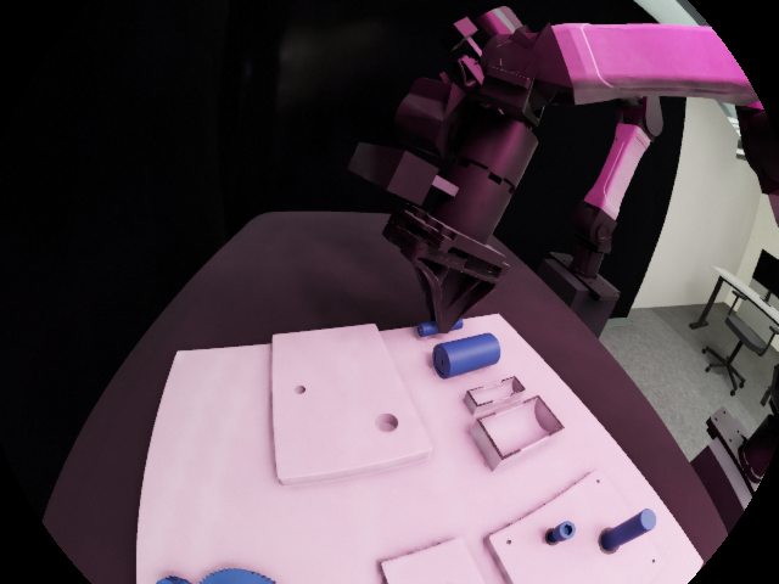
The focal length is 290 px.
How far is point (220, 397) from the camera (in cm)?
20.5
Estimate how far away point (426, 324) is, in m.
0.29
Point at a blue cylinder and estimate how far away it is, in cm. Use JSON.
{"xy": [606, 534], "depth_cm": 10.1}
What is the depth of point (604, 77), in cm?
11.7
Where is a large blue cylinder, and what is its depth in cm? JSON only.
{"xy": [463, 360], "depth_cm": 23.8}
